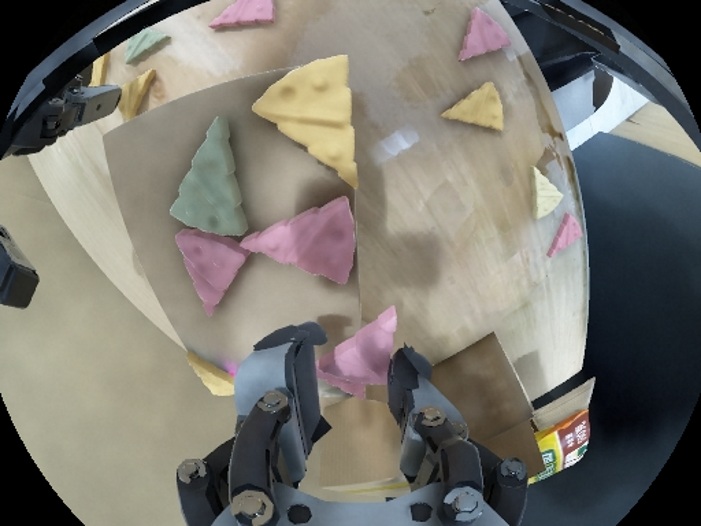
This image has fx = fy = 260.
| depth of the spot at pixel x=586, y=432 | 16.9 cm |
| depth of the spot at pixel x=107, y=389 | 16.8 cm |
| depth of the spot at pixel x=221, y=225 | 9.8 cm |
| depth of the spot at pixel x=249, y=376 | 7.1 cm |
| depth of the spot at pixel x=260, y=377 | 7.1 cm |
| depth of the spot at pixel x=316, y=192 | 10.0 cm |
